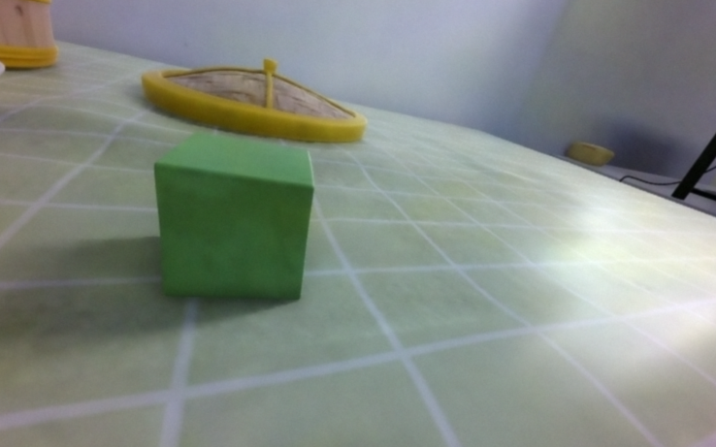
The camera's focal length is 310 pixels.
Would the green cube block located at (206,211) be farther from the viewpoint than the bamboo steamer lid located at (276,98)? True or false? False.
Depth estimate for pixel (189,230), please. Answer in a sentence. I'd say 7.3 cm.
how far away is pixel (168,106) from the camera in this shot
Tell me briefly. 24.7 cm or so.
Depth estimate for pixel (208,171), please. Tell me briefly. 6.7 cm.
